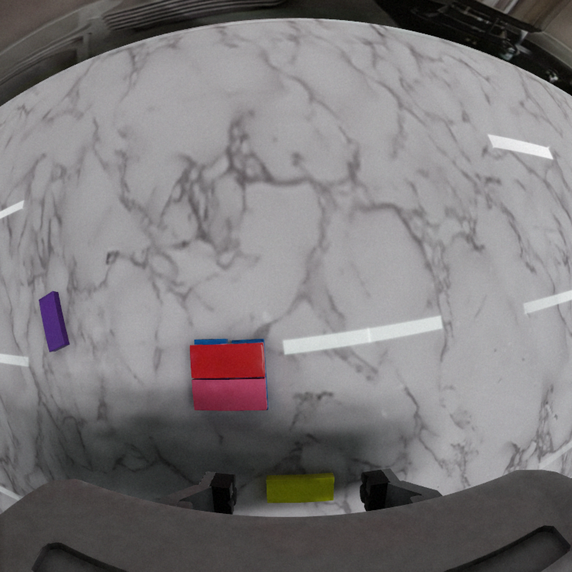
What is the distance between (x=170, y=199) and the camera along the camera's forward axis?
0.605ft

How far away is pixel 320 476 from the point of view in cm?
15.3

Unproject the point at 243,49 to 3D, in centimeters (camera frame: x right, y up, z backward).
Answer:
(-4.1, 23.2, -21.1)

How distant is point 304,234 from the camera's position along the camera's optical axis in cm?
18.1

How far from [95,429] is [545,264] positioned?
1.284 feet

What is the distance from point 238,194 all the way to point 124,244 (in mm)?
90

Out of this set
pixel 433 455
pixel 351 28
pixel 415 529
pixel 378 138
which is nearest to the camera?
pixel 415 529

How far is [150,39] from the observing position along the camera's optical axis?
21.9cm

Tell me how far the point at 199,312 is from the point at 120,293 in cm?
6.1

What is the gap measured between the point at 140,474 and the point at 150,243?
0.543ft

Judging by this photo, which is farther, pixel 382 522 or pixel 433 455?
pixel 433 455

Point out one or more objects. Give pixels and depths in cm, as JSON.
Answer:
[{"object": "yellow block", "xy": [321, 489], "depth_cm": 14.9}, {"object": "red block", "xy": [247, 364], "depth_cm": 15.4}, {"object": "purple block", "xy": [57, 339], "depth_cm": 16.2}]

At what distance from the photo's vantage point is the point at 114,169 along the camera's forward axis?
0.189 metres

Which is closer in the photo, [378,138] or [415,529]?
[415,529]

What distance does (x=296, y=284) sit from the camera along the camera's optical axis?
0.576 ft

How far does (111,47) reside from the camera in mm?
238

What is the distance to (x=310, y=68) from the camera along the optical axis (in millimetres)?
206

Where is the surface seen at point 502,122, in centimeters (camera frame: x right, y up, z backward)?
(22.6, 17.1, -20.3)
